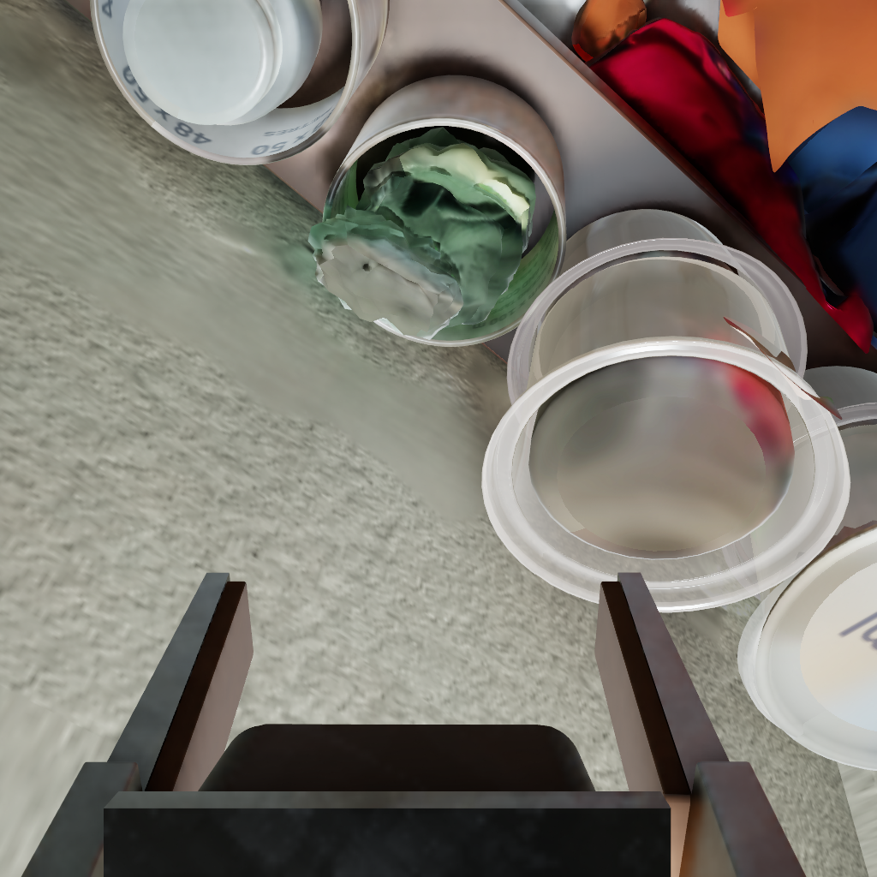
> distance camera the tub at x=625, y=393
26.4 cm.
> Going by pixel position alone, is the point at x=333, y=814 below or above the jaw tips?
Below.
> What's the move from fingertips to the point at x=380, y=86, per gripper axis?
1.8 cm to the left, 7.2 cm up, 22.0 cm forward.
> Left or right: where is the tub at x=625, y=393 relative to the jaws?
Right.
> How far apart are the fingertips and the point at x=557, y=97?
22.9 cm.
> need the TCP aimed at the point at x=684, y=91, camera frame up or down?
Up.
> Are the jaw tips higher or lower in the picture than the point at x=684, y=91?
Lower.
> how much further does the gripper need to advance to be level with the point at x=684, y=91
23.6 cm.
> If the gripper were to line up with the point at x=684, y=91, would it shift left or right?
Right.
